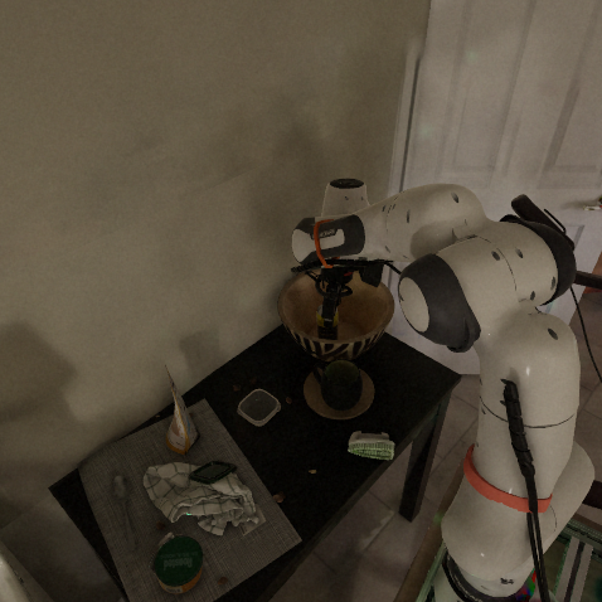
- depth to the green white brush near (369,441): 118.0 cm
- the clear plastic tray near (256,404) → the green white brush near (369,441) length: 30.5 cm
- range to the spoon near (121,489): 113.5 cm
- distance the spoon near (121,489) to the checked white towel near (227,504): 25.6 cm
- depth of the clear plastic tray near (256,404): 130.9 cm
